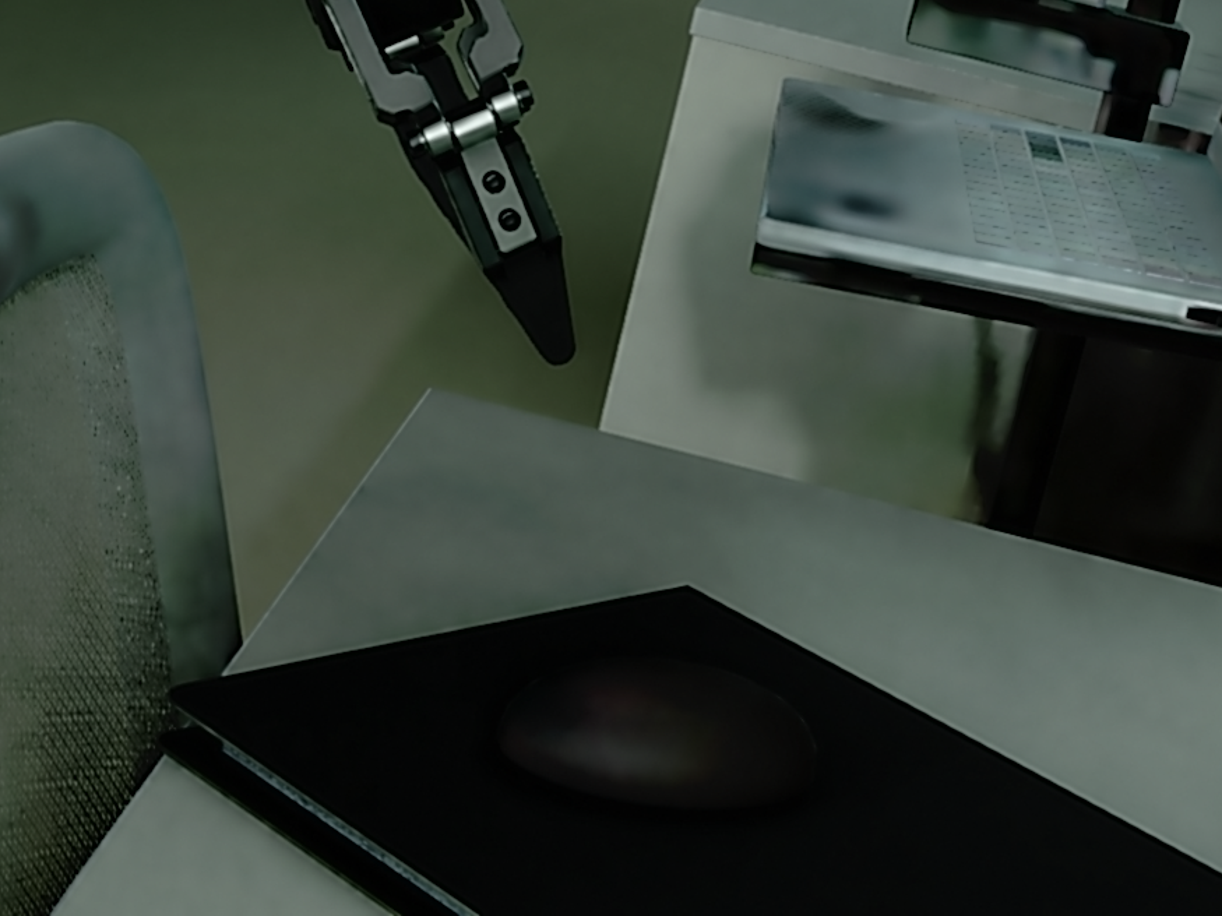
longest side of the mouse ... 4 in
depth at the laptop at (1208,217) ... 54 in
the mouse distance from lens ... 33 in
